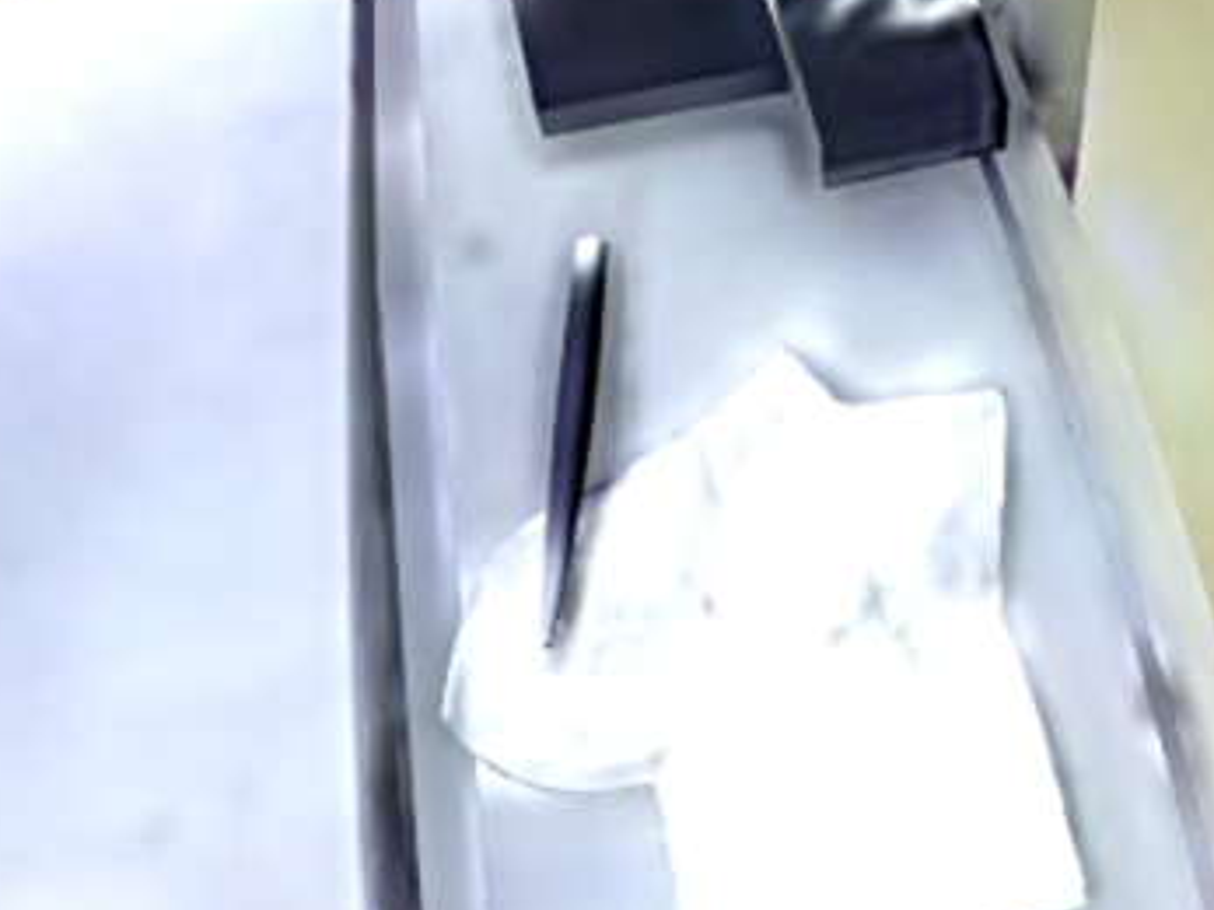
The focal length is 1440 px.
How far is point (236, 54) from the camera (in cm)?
36.4
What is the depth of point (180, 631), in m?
0.269
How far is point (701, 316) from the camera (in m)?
0.318
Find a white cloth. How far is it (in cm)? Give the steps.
Position in the image: (862, 764)
Opposite edges: (444, 708), (999, 619)
Span in the image = √((999 - 444)² + (708 - 619)²) = 562 px
True span ≈ 10.8 cm
Depth = focal length × true span / span in the image = 1440 × 10.8 / 562 = 27.7 cm
